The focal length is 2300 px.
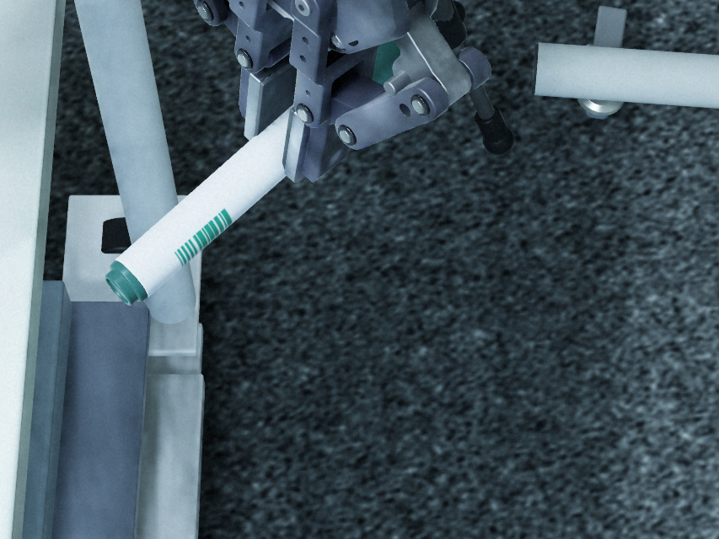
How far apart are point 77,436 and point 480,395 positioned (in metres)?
0.291

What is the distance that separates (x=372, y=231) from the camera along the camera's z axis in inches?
67.44

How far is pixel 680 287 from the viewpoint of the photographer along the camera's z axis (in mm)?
1686

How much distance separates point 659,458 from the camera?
162.9cm

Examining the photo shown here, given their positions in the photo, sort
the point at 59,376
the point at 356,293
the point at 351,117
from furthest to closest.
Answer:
1. the point at 356,293
2. the point at 59,376
3. the point at 351,117

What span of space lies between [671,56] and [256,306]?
1.152 feet

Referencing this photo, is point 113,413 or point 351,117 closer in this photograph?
point 351,117

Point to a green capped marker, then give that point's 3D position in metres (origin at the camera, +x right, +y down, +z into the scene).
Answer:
[169,243], at (-0.063, -0.009, 0.761)

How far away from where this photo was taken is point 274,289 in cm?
169.5

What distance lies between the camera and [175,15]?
179.9 centimetres

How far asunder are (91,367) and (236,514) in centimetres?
14.5

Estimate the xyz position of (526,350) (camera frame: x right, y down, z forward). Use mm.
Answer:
(121, 59, 1668)

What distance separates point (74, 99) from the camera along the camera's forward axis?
1769mm

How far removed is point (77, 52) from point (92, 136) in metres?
0.077

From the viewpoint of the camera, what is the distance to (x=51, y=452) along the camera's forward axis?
5.079ft

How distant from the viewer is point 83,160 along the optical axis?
174.6 centimetres

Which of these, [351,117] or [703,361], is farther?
[703,361]

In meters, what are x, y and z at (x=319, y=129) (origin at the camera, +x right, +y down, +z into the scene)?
(-0.013, -0.046, 0.752)
